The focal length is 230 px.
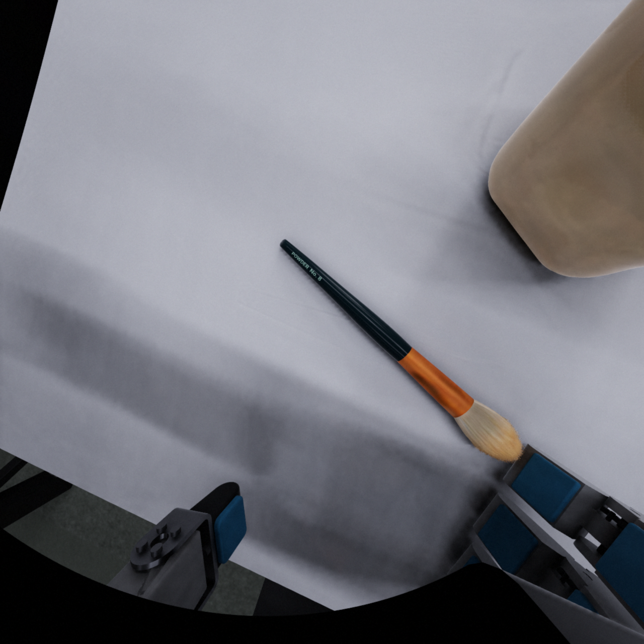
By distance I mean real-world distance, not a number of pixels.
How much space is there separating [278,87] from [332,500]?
10.79 inches

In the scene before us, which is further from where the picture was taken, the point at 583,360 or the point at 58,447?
the point at 58,447

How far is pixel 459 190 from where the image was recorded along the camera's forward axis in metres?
0.140

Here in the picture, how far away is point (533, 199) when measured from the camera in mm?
106

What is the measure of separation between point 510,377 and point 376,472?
0.100m

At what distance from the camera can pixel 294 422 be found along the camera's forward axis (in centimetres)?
15.3

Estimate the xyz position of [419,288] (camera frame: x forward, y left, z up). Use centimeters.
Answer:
(14.3, -6.1, 2.1)

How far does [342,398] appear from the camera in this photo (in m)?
0.149

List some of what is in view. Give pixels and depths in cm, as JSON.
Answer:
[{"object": "makeup brush", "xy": [481, 424], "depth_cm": 12.4}]

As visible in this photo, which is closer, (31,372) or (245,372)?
(245,372)

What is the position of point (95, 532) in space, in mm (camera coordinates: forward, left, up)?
(935, 919, -852)

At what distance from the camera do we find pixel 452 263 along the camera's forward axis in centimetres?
14.0

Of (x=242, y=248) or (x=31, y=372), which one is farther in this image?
(x=31, y=372)

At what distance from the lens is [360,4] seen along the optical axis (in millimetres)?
145

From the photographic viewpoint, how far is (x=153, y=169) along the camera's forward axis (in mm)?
164

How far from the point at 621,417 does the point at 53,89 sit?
43.7 centimetres

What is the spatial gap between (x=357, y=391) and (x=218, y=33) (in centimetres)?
25.8

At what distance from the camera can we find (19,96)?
0.578m
